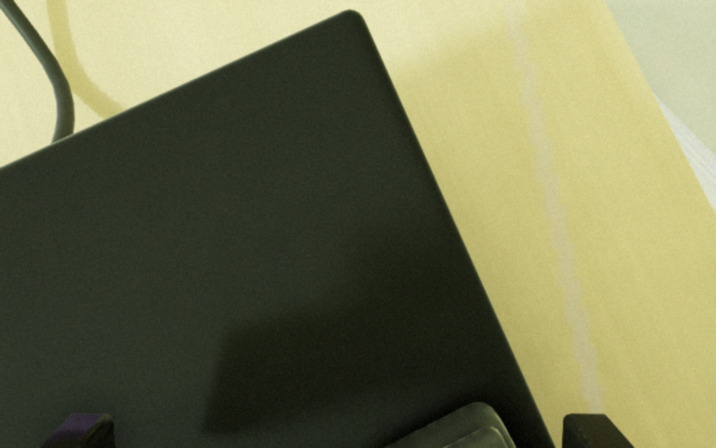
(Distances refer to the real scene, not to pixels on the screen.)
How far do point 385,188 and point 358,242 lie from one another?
1.4 cm

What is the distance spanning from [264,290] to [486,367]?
0.172 ft

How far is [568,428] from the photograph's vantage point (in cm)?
8.6

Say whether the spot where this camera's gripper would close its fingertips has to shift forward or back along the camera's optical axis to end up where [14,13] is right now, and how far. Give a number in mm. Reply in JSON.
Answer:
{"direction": "forward", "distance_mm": 103}

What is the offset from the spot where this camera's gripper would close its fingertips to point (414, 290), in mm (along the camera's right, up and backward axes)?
(16, 29, -2)

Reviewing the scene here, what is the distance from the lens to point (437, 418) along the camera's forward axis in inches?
4.01

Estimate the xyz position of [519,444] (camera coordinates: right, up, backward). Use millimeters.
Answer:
(35, -47, -100)

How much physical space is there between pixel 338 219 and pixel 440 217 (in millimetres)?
23

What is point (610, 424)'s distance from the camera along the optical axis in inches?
3.30

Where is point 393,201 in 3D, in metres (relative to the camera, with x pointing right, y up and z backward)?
(0.008, 0.005, -0.107)

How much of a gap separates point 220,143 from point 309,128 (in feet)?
0.072

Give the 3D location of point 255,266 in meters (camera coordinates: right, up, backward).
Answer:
(-0.024, -0.010, -0.109)

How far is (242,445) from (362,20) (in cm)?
10.3

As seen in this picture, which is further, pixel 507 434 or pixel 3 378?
pixel 3 378

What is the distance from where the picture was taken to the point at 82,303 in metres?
0.112

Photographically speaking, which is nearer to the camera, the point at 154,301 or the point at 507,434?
the point at 507,434

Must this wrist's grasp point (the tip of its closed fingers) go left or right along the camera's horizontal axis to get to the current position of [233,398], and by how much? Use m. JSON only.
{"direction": "left", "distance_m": 0.025}

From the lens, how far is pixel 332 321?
106 millimetres

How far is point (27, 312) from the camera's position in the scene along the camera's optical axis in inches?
4.46

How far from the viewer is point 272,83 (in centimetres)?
11.3

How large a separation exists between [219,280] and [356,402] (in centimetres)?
4.2

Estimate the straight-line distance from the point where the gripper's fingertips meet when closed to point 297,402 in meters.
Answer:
0.011

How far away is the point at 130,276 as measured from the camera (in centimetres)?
11.2

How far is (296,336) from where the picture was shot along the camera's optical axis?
0.349 ft
